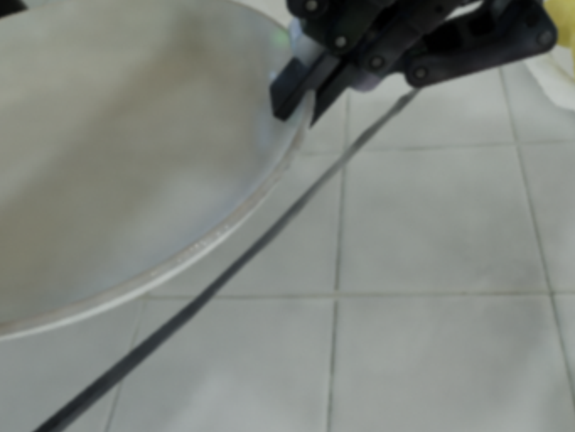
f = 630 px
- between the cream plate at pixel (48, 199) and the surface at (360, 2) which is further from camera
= cream plate at pixel (48, 199)
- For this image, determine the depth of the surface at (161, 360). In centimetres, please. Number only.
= 34.5
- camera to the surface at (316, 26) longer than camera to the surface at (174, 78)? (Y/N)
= N.
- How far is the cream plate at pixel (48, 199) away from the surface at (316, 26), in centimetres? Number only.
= 12.9
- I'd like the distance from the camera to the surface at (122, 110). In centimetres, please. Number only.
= 29.6
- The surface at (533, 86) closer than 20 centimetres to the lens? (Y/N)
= N.
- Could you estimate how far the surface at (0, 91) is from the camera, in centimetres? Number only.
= 31.7
